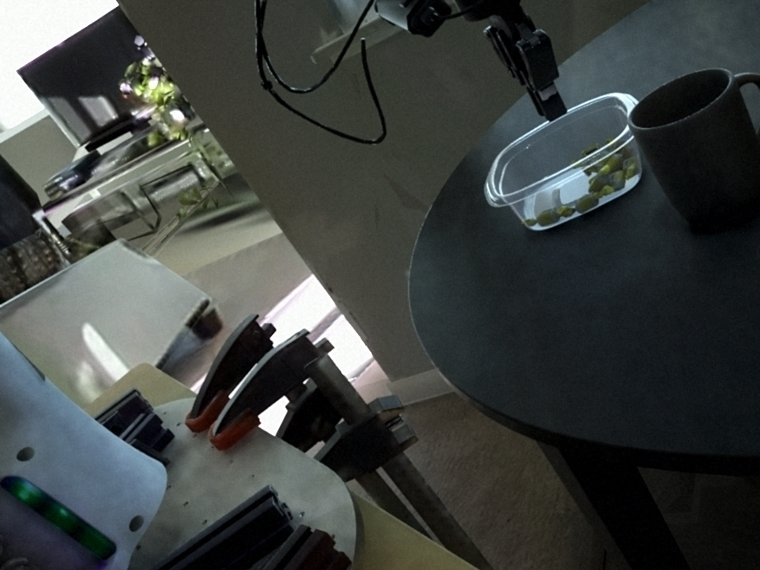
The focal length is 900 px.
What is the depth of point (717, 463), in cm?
54.3
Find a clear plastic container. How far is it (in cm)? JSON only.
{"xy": [523, 165], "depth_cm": 99.0}
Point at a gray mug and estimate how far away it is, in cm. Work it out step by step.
Pixel: (674, 124)
Edge pixels: (684, 75), (755, 208)
Size in pixels = sqrt((755 - 684)^2 + (208 - 75)^2) = 151 px
Physical size ≈ 12.6 cm
Distance = focal length * physical size / size in pixels = 900 * 12.6 / 151 = 75.1 cm
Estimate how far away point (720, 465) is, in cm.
54.3
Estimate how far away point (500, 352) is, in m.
0.759
